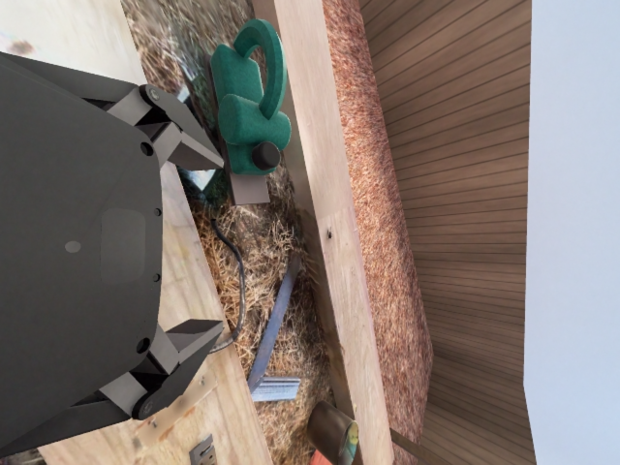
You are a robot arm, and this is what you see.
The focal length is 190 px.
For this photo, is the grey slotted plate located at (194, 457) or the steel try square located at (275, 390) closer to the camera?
the grey slotted plate
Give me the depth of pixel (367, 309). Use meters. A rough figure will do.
around 0.60 m
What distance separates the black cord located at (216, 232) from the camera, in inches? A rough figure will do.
around 12 in
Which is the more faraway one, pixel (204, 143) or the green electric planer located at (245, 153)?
the green electric planer located at (245, 153)
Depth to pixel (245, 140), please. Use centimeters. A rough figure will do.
around 30 cm
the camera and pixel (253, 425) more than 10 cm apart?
yes
